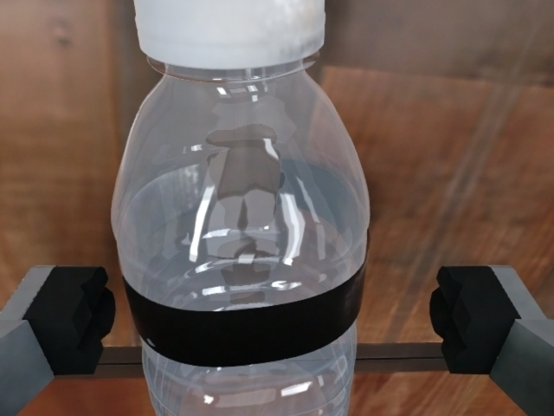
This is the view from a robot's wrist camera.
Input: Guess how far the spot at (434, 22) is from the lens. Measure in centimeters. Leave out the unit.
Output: 10.8
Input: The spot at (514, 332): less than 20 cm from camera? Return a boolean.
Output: True
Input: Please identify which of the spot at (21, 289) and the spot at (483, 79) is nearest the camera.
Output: spot at (21, 289)
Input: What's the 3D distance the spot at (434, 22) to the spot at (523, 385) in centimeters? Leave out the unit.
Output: 8.5
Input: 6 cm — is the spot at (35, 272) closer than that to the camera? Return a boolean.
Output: False
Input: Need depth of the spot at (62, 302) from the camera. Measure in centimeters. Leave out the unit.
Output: 8.6
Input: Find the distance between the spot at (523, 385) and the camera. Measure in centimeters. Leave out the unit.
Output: 8.5
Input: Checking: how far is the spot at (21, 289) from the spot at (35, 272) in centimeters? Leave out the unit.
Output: 0.5
